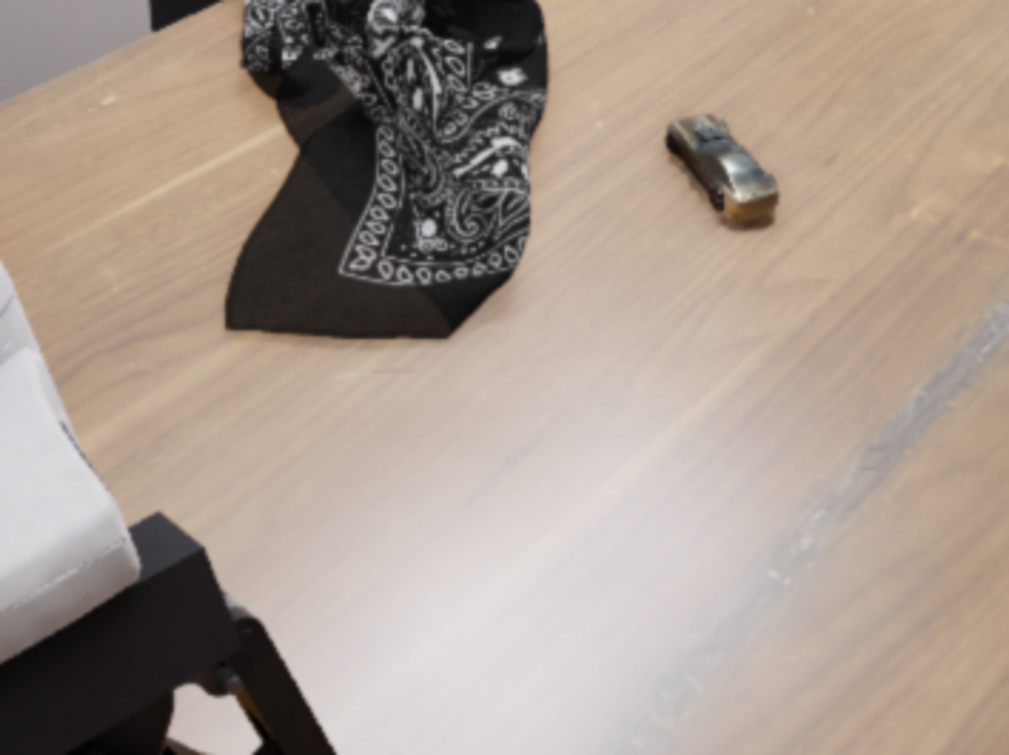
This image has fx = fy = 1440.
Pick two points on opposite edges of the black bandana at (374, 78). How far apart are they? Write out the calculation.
True size ≈ 16.4 cm
Edge pixels: (253, 81), (546, 76)
Size in pixels = sqrt((546 - 253)^2 + (81 - 76)^2) = 293 px
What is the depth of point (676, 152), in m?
0.807
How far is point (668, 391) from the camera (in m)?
0.690
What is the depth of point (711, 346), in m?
0.714
